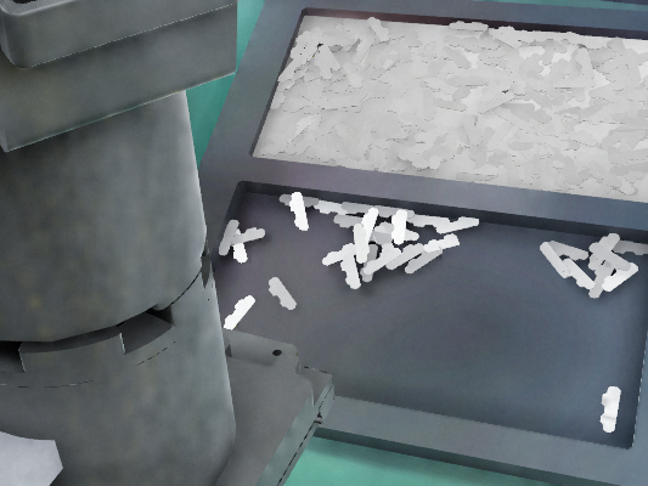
(1) What distance is the small grey flat strip at (286, 295) from the camera at?
A: 0.734 metres
B: 0.387 metres
Solution: B: 0.387 metres
(2) From the viewpoint of this shot, is point (444, 221) under 0.8 metres away?
A: Yes
B: No
Solution: A: Yes
(3) Please verify whether the lens is less than 0.2 metres from the small white flat strip at (300, 210).
A: Yes
B: No
Solution: B: No
(4) Is the camera closer to point (421, 472) than to point (178, 152)?
A: No
B: Yes
Solution: A: No
